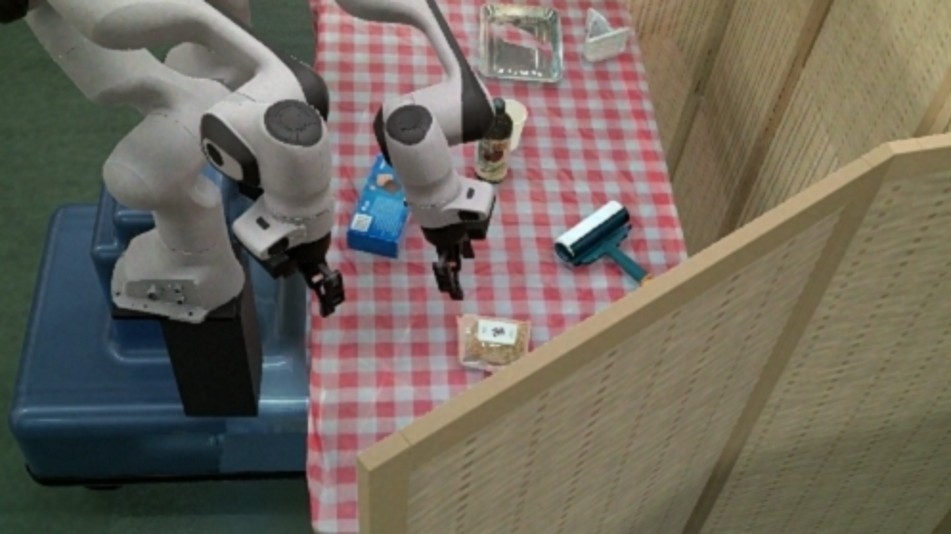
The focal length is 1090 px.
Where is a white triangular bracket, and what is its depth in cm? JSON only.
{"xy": [615, 39], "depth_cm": 238.5}
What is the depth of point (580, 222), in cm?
207.2
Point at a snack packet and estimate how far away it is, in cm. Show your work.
Position in the image: (490, 355)
Edges: (488, 371), (494, 318)
Apparent span = √((494 - 488)² + (371 - 318)²) = 53 px
Physical span ≈ 9.4 cm
Depth = focal length · physical span / apparent span = 1090 · 9.4 / 53 = 193.3 cm
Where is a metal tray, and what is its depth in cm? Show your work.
Position in the image: (548, 22)
Edges: (478, 39), (562, 44)
Apparent span = √((562 - 478)² + (44 - 39)²) = 84 px
Physical span ≈ 18.4 cm
Depth = focal length · physical span / apparent span = 1090 · 18.4 / 84 = 238.8 cm
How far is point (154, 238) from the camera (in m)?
1.848
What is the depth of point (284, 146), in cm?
129.1
